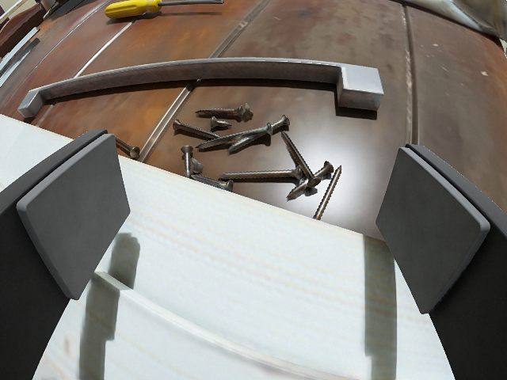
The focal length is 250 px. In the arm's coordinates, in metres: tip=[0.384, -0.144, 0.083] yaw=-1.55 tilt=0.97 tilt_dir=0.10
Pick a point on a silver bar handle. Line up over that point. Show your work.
Silver bar handle: at (353, 85)
Going straight down, the gripper lands at: (260, 208)
Offset right in the image ≈ 0.045 m
Offset up in the image ≈ 0.064 m
Image right, in the arm's axes = (cos(yaw), sin(yaw)) = (cos(-1.55), sin(-1.55)) = (0.021, -1.000)
Image up, in the arm's axes = (-sin(yaw), cos(yaw)) = (1.000, 0.021)
Move = offset right × image right + offset up × image up = 0.045 × (0.021, -1.000) + 0.064 × (1.000, 0.021) = (0.065, -0.044) m
Goal = tip + move = (0.384, -0.144) + (0.065, -0.044) = (0.449, -0.188) m
Distance to move = √(0.065² + (-0.044)²) = 0.078 m
Lined up before moving (within 0.02 m)? 0.078 ≥ 0.02, so no
